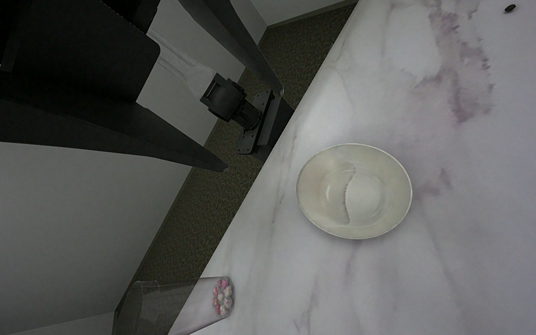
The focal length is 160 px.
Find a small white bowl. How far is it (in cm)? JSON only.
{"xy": [363, 184], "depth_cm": 21.5}
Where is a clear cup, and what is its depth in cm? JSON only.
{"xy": [148, 301], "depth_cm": 20.0}
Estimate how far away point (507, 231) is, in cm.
13.3
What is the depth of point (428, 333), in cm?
14.1
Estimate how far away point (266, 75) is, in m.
0.08
